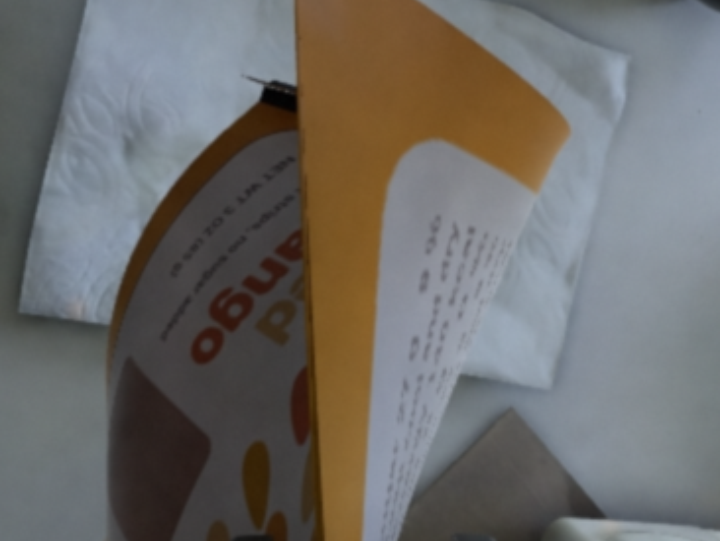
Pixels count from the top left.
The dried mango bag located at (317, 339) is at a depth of 0.10 m.
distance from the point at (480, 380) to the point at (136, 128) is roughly 0.23 m
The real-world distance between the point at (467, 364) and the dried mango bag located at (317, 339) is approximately 0.41 m.
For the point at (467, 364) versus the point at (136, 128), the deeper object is the point at (467, 364).
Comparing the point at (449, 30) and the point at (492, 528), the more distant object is the point at (492, 528).
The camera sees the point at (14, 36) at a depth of 0.41 m.
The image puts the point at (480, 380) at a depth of 0.53 m.
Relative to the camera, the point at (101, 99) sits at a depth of 0.41 m.
